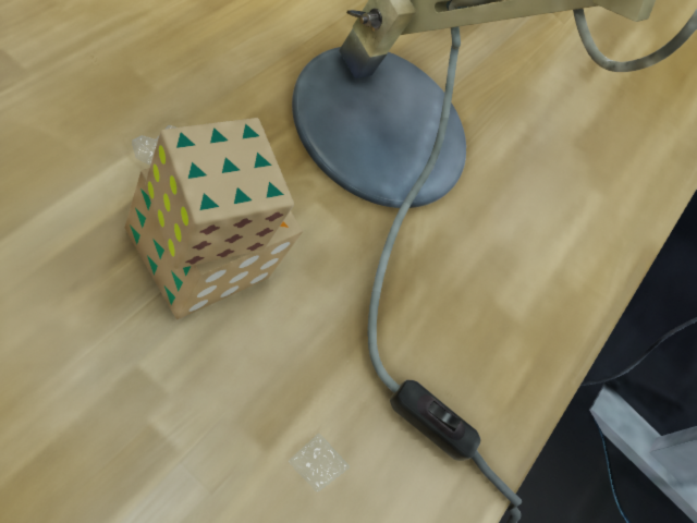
| depth of the black inline switch @ (447, 437) | 47 cm |
| depth offset the inline switch cable @ (488, 472) relative to the stacked puzzle cube @ (217, 174) | 12 cm |
| Euclidean distance the stacked puzzle cube @ (217, 174) to the lamp cord @ (384, 254) | 18 cm |
| the lamp cord @ (384, 254) z-depth | 51 cm |
| the surface at (456, 442) z-depth | 47 cm |
| the inline switch cable @ (488, 472)–the black inline switch @ (447, 437) distance | 4 cm |
| estimated depth of the surface at (389, 398) | 48 cm |
| viewer distance to the surface at (279, 142) | 54 cm |
